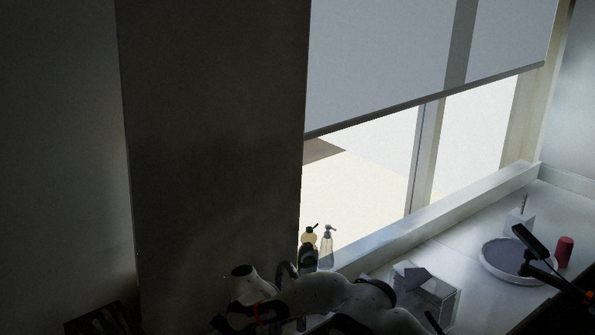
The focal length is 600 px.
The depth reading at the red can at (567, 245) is 8.5ft.
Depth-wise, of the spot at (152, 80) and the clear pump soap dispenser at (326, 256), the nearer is the spot at (152, 80).
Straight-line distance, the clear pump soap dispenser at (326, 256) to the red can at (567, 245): 3.6ft.
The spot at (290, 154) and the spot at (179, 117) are 1.6ft apart.
